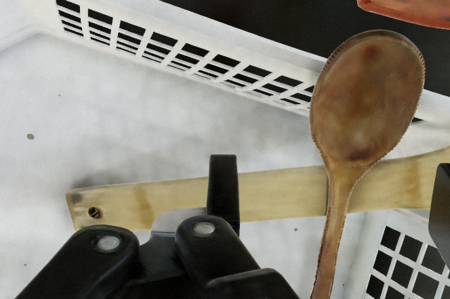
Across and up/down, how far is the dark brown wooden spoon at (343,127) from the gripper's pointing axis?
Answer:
17 millimeters right, 12 millimeters down
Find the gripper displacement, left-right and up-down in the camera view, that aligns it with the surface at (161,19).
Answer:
55 millimeters left, 32 millimeters up
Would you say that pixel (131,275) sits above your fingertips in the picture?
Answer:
no
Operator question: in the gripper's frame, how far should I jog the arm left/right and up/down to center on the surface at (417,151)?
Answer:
70 millimeters right, 52 millimeters down
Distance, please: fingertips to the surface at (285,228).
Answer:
about 189 millimeters
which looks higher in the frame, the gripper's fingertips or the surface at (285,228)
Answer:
the gripper's fingertips
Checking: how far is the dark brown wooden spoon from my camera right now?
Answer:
about 244 millimeters
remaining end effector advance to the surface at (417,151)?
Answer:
about 146 millimeters
